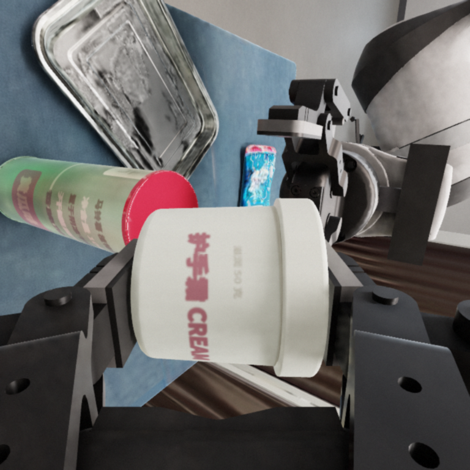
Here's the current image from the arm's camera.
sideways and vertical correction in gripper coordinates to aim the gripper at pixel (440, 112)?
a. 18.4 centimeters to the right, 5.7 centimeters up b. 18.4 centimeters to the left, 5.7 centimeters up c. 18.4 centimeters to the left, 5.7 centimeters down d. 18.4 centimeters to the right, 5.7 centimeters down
a

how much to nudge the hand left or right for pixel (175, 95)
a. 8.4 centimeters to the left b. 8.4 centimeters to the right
a

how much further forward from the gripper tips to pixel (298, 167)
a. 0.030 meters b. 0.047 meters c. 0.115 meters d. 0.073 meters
c

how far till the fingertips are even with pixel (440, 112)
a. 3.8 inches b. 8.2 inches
b

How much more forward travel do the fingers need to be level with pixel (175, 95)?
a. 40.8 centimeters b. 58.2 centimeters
a

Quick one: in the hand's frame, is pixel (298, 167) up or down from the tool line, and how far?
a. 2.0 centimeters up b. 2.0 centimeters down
a

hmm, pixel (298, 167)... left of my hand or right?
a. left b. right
b

